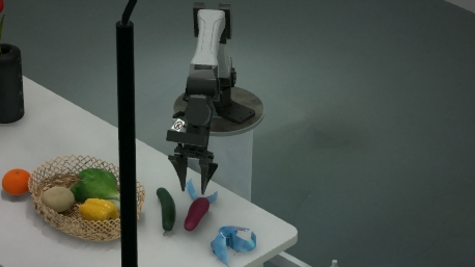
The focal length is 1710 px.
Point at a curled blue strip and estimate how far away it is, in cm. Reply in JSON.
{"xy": [220, 245], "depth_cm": 396.6}
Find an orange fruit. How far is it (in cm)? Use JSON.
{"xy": [15, 186], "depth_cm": 413.6}
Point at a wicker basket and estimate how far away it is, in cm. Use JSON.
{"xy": [75, 225], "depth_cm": 399.6}
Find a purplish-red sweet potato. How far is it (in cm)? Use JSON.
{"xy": [195, 218], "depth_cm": 405.1}
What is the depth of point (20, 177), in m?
4.145
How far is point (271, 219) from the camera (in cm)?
409.7
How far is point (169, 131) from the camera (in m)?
3.934
